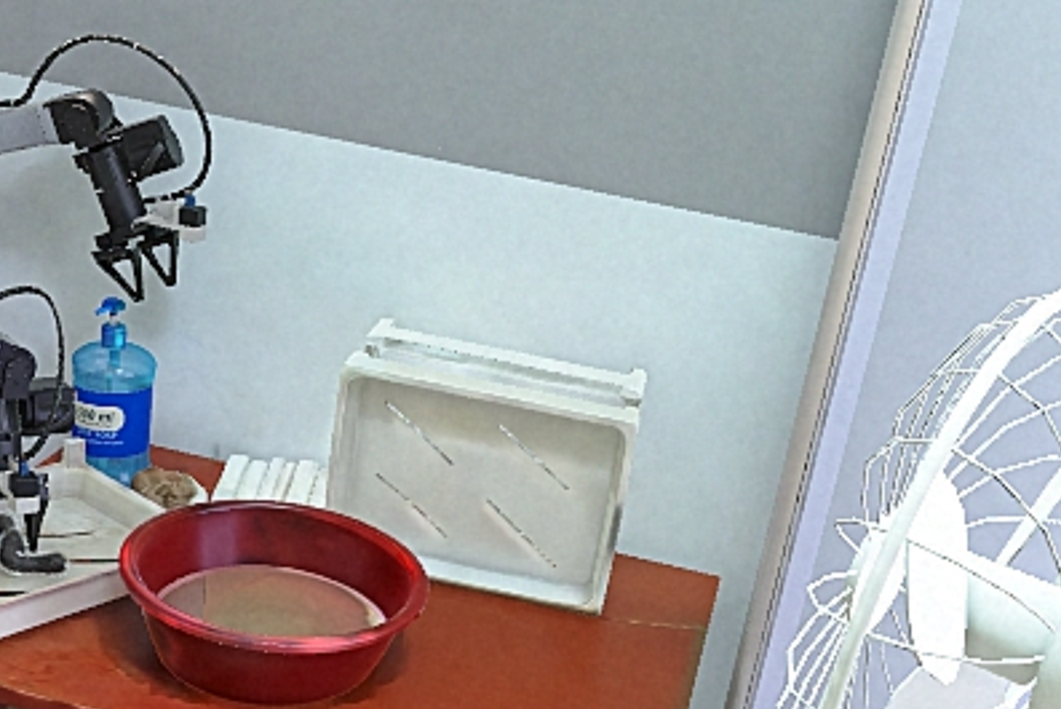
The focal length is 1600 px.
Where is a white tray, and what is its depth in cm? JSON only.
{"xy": [447, 408], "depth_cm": 215.3}
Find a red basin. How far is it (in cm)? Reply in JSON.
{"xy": [199, 573], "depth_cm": 205.5}
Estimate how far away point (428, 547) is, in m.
2.24
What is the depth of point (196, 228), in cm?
217.3
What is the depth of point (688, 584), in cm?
234.0
